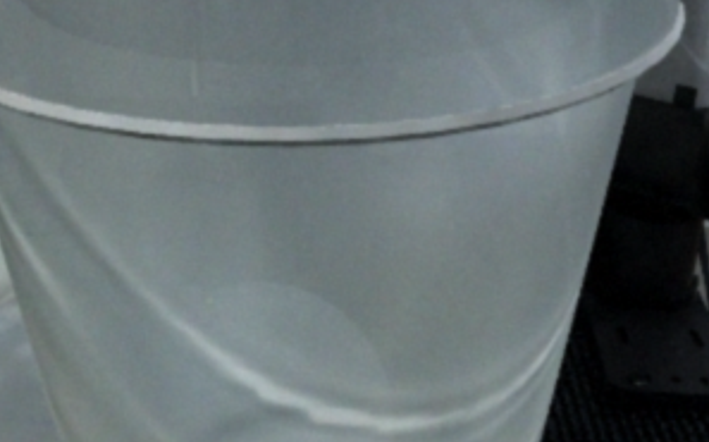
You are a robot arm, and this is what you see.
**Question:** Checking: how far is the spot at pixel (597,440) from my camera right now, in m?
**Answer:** I'd estimate 0.462 m.

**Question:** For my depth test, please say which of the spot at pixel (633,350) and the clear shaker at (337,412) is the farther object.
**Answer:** The spot at pixel (633,350), it's more distant.

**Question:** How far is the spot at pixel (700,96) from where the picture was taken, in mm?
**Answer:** The spot at pixel (700,96) sits about 430 mm away.

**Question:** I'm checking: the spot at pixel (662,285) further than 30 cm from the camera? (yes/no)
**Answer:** Yes

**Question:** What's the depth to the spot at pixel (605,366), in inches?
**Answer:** About 19.0 in from the camera.

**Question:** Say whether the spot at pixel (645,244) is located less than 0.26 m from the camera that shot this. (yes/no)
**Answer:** No

